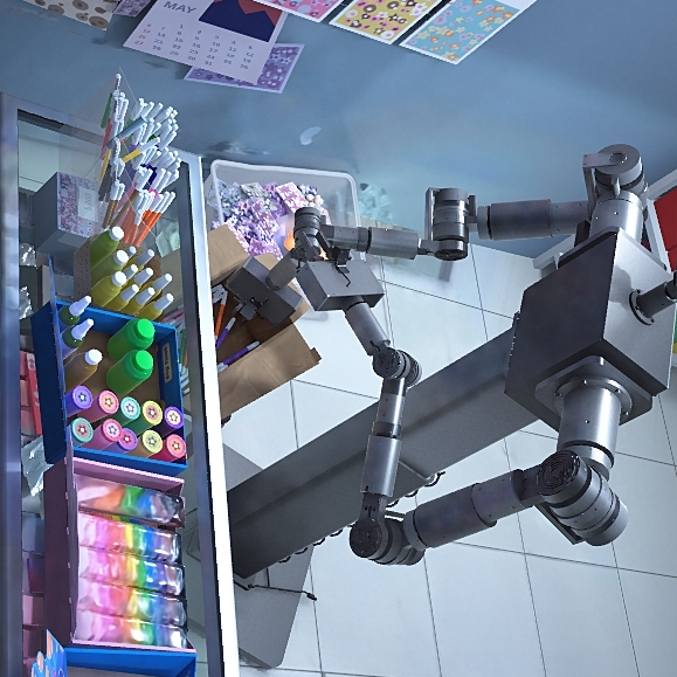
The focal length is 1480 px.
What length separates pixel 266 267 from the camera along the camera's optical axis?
10.501ft

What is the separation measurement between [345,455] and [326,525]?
0.799 ft

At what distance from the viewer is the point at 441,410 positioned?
9.767 feet

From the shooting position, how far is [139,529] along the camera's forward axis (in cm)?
216.6

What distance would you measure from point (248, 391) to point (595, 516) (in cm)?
88.8

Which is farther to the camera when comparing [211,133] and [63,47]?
[211,133]

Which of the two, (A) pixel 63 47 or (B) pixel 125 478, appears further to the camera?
(A) pixel 63 47

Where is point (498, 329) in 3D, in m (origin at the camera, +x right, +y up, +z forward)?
(0.513, 0.030, 4.737)

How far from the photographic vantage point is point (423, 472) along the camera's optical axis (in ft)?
10.289

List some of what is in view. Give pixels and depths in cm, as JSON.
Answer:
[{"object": "purple cylinder", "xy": [82, 400], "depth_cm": 218.0}, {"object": "display box", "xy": [64, 551], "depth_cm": 206.4}]

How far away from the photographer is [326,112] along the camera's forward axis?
3.972m

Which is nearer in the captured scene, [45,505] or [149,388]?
[45,505]

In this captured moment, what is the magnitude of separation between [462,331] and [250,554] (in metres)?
1.359

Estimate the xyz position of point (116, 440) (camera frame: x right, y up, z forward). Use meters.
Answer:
(-0.327, -0.150, 2.175)

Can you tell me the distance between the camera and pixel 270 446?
12.861 feet

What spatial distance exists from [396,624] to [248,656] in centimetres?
53.0

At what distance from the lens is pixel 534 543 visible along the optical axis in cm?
441.8

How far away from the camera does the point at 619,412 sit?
2.640 m
